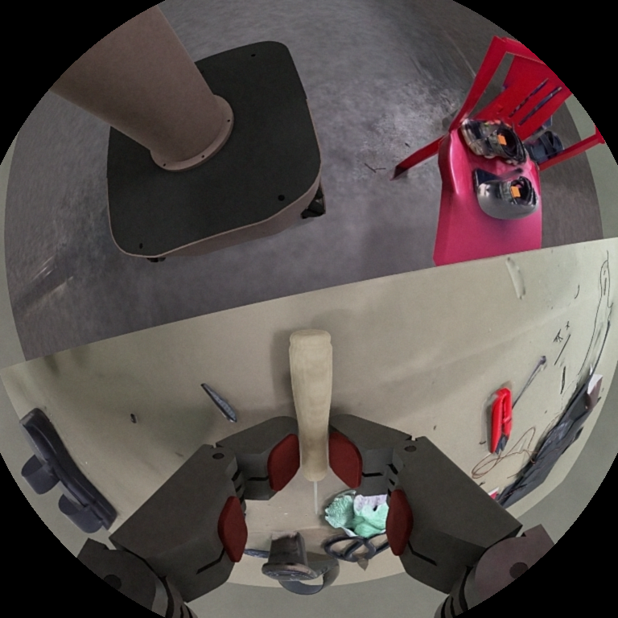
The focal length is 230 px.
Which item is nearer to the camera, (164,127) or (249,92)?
(164,127)

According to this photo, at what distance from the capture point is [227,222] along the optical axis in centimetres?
38.6

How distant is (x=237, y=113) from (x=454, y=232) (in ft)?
1.580

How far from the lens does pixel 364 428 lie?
4.64 inches

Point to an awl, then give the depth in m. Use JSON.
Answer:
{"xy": [313, 380], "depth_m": 0.113}

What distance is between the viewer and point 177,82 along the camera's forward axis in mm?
166

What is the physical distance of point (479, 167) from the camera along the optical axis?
0.330 metres

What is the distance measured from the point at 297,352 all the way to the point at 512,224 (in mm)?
554

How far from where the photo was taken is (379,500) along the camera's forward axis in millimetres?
155

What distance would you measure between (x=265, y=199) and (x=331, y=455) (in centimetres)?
39.2

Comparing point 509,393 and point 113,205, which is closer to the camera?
point 509,393

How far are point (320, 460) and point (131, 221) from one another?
1.770 ft

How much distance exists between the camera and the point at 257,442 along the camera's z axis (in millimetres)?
106

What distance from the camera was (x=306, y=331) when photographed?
0.404 feet

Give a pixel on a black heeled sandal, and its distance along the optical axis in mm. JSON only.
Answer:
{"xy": [284, 557], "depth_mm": 155}

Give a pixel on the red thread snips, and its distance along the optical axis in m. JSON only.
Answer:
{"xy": [494, 431], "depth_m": 0.156}

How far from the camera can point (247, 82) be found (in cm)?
31.9

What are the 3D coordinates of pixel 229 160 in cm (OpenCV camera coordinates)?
(-14.8, -27.7, 36.1)

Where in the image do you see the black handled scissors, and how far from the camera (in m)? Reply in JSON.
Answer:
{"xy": [327, 545], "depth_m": 0.191}

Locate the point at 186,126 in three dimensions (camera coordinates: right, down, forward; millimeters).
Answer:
(-192, -285, 253)

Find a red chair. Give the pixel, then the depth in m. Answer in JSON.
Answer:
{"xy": [475, 234], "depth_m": 0.363}

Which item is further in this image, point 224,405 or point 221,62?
point 221,62
